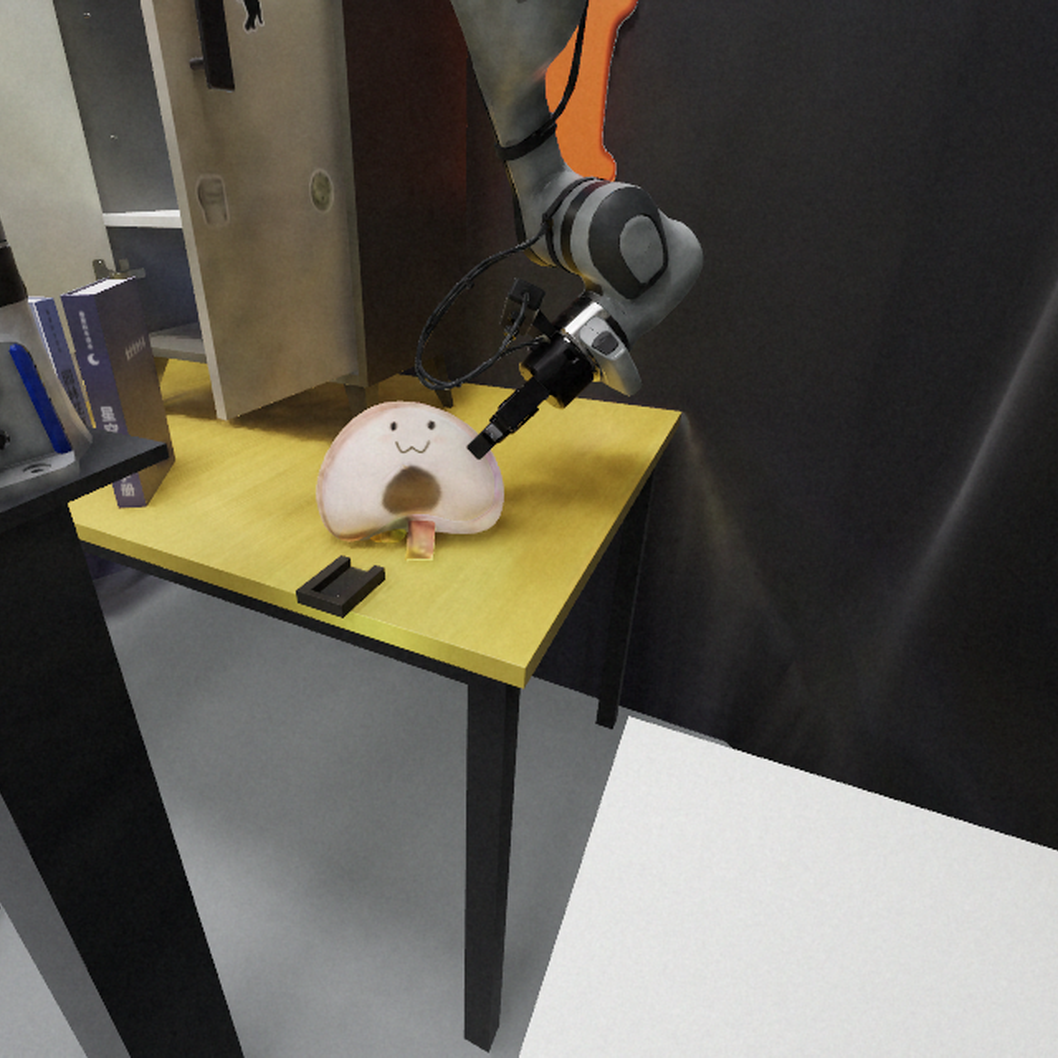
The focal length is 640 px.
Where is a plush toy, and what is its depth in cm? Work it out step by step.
Location: (395, 443)
Endpoints: (326, 454), (502, 508)
Apparent size = √((502 - 326)² + (508 - 454)²) = 184 px
Physical size ≈ 21.2 cm
Depth = focal length · physical size / apparent size = 640 · 21.2 / 184 = 73.7 cm
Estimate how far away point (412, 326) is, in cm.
98.8
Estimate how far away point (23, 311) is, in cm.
42.6
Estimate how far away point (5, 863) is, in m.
0.545
